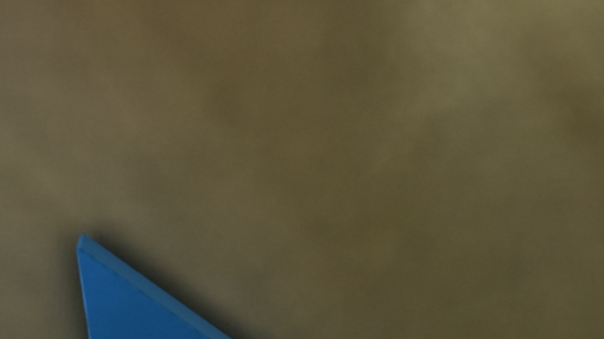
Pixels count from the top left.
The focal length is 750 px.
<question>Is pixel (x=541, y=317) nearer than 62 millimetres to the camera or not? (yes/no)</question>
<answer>no</answer>
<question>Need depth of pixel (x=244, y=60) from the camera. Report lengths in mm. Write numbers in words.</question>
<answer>seventy-seven millimetres</answer>
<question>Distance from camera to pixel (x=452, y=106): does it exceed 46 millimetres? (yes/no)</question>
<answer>yes</answer>
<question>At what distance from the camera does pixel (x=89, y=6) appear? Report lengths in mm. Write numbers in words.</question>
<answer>seventy-two millimetres</answer>
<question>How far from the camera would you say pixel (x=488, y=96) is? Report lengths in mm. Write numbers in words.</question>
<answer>eighty-two millimetres</answer>
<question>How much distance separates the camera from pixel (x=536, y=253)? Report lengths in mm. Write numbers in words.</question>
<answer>ninety-two millimetres</answer>
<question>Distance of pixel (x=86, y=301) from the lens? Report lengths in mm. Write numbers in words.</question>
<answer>eighty-four millimetres</answer>
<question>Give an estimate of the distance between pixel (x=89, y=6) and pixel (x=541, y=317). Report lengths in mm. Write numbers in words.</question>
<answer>sixty-six millimetres</answer>
